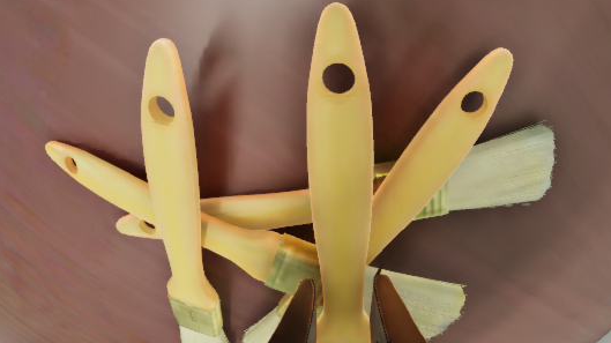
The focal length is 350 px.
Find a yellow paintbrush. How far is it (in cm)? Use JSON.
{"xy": [344, 325], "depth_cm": 9.8}
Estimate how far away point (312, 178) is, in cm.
8.4
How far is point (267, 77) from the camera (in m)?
0.103
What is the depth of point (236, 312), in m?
0.149
